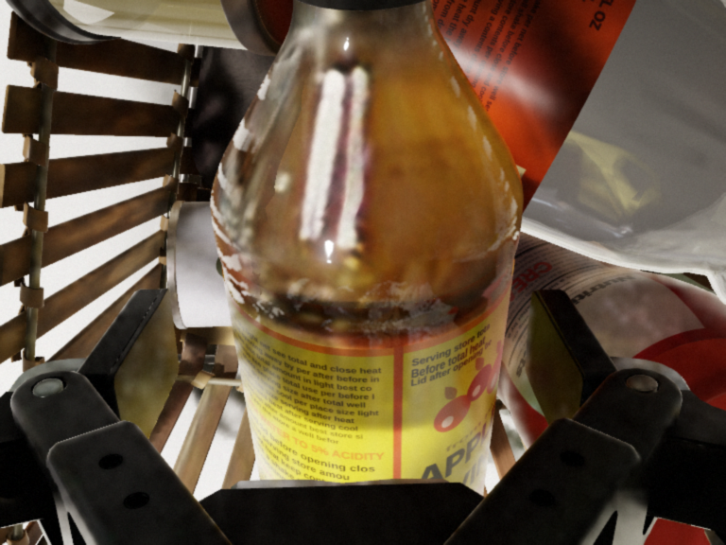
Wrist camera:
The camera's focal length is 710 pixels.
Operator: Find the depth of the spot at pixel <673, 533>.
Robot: 0.178m
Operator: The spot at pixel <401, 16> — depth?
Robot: 0.126m
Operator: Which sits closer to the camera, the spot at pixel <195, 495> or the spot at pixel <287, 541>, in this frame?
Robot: The spot at pixel <287, 541>
